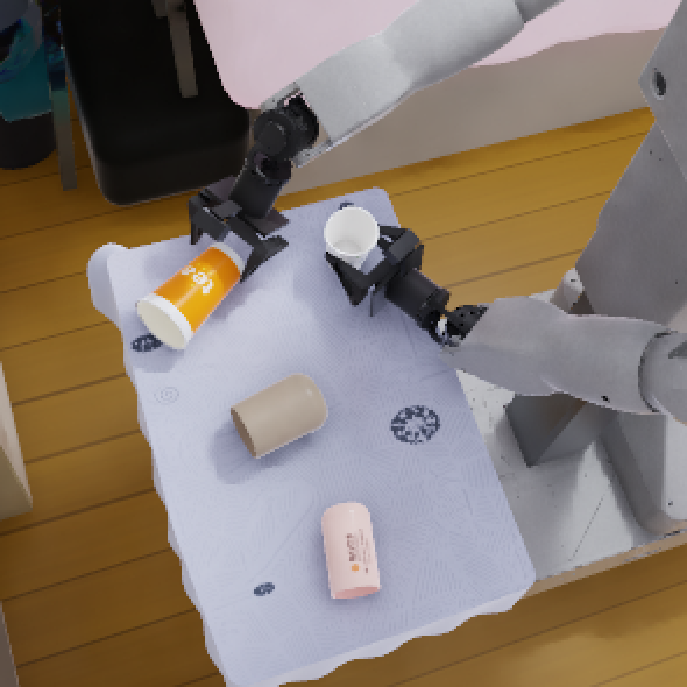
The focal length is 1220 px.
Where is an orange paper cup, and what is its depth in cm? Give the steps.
Pixel: (189, 287)
Opposite edges: (153, 333), (234, 251)
Size in the image = √((234 − 153)² + (333 − 251)²) = 115 px
Actual size ≈ 15.2 cm
Depth = focal length × actual size / size in the image = 1220 × 15.2 / 115 = 161.3 cm
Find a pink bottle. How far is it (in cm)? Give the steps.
Pixel: (357, 536)
Opposite edges: (342, 503), (356, 595)
Size in the image = √((356 − 342)² + (595 − 503)²) = 93 px
Actual size ≈ 11.9 cm
Depth = focal length × actual size / size in the image = 1220 × 11.9 / 93 = 156.1 cm
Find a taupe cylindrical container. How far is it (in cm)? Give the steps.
Pixel: (292, 411)
Opposite edges: (266, 386), (293, 440)
Size in the image = √((293 − 266)² + (440 − 386)²) = 60 px
Actual size ≈ 7.5 cm
Depth = focal length × actual size / size in the image = 1220 × 7.5 / 60 = 152.5 cm
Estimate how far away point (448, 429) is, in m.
1.613
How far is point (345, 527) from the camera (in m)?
1.478
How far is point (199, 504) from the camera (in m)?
1.529
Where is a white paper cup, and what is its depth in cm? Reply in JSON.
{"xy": [345, 227], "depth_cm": 167.4}
